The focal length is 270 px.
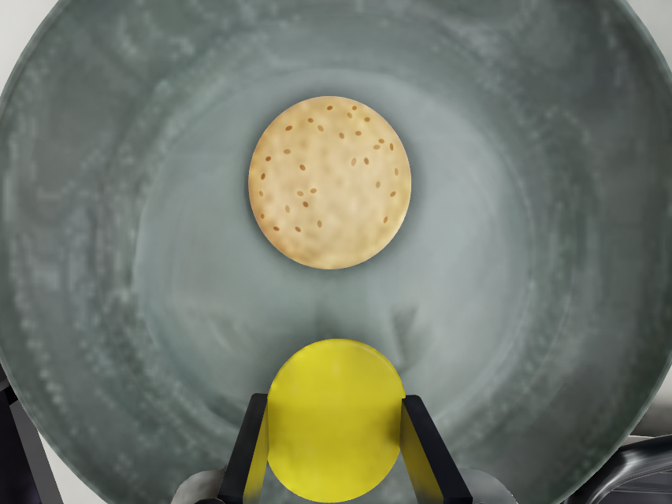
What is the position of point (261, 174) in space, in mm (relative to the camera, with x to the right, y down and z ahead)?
(-28, -28, 98)

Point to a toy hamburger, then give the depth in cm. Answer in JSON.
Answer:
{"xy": [352, 193], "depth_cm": 9.6}

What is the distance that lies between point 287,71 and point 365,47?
3.2 centimetres

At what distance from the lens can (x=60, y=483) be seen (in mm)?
141

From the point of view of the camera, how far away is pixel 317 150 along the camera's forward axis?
0.304 feet

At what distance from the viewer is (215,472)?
74mm

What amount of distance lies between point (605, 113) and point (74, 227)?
20.2cm

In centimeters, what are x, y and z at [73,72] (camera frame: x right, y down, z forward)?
(-8.6, -5.8, 8.1)

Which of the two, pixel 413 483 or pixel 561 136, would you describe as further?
pixel 561 136

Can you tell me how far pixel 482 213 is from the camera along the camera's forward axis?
0.409ft

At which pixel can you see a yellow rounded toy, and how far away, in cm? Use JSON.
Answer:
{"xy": [346, 405], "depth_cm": 10.2}

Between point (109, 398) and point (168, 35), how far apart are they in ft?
0.491

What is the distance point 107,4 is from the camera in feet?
0.250

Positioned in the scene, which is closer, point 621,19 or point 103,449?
point 621,19

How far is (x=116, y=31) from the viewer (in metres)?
0.081

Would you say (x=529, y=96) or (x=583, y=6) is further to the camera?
(x=529, y=96)

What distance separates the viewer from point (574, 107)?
106 mm

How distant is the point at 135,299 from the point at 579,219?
0.198 meters

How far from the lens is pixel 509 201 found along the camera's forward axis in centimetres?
12.5
